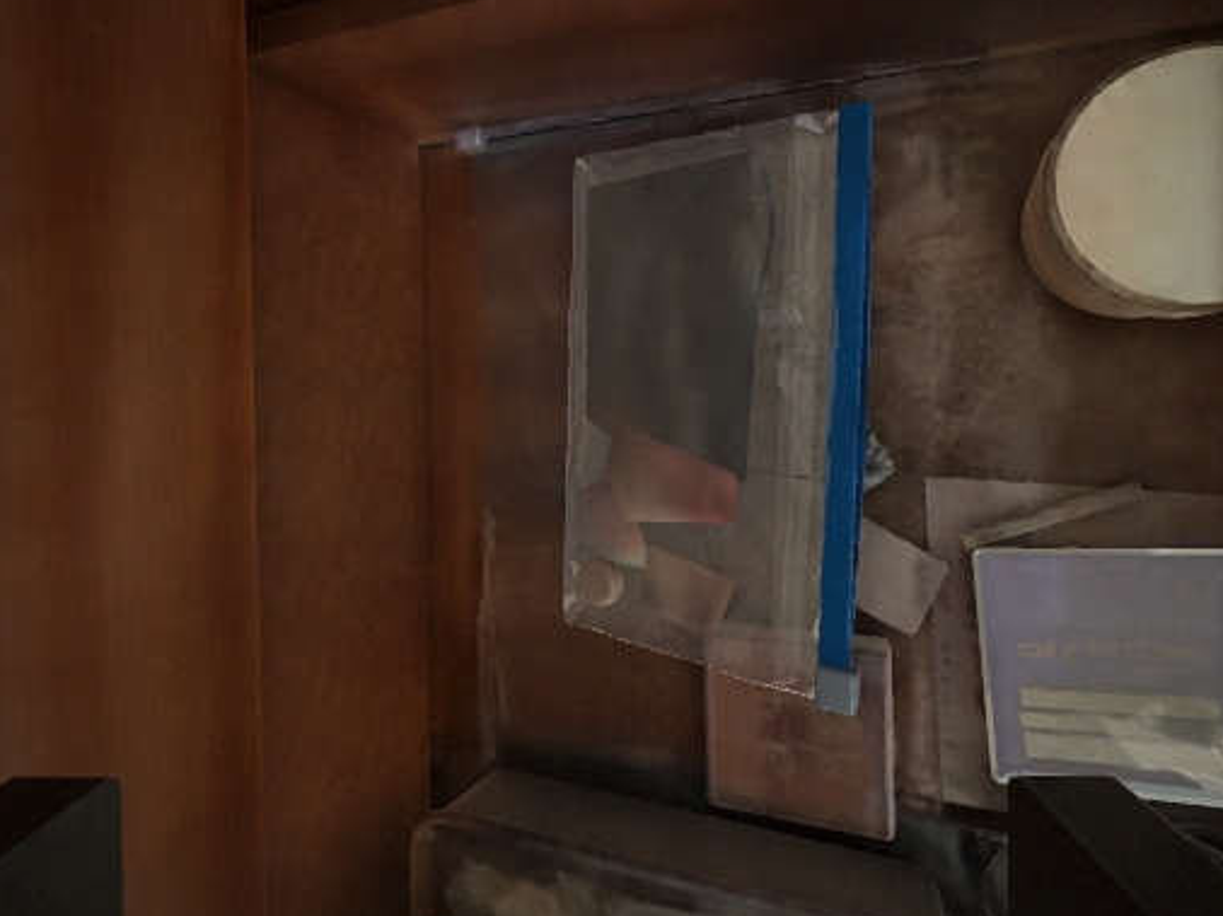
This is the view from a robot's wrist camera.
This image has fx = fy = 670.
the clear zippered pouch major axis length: 19 cm.
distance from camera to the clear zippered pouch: 24 cm.
